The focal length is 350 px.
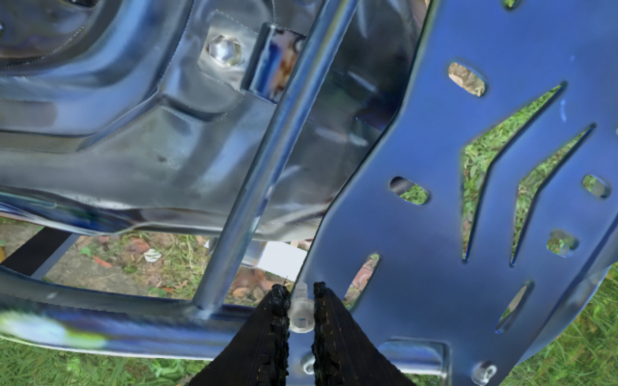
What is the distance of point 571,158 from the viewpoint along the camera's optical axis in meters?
0.181

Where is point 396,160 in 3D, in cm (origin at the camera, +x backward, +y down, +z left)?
(-15.5, -1.4, -3.8)

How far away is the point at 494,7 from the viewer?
148mm

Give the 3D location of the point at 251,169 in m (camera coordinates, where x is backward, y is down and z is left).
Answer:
(-0.154, -0.010, 0.025)

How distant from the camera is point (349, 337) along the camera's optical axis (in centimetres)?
6.5

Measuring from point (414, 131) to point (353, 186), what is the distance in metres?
0.036

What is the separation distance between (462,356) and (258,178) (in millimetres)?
153

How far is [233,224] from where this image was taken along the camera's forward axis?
0.513 ft

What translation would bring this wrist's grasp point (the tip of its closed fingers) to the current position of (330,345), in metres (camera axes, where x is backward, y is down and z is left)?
(0.035, -0.003, -0.006)

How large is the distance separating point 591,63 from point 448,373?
176mm

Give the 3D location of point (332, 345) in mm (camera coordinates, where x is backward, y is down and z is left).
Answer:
(-63, 27, -4)

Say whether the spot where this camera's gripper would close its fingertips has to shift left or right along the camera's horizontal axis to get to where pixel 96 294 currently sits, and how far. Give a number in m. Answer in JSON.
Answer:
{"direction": "left", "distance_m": 0.090}

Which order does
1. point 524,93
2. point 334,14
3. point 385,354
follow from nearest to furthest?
point 334,14 < point 524,93 < point 385,354

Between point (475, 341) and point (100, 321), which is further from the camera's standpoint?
point (475, 341)

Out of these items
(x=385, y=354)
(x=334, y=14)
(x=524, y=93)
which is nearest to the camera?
(x=334, y=14)

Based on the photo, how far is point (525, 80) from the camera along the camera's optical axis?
161mm

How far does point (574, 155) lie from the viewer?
181 mm

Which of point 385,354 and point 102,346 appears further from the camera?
point 385,354

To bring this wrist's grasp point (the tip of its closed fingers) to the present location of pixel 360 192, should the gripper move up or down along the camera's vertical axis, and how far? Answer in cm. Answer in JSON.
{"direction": "up", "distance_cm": 3.1}

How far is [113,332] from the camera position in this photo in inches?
5.76

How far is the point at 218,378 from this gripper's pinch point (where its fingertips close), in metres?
0.047

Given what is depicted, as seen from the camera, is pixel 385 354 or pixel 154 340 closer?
pixel 154 340

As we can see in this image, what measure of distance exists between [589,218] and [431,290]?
0.328ft

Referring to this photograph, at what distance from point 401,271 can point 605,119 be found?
130 mm

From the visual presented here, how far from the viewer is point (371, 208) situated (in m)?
0.158

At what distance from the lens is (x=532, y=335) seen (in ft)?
0.686

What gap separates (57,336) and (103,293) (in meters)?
0.022
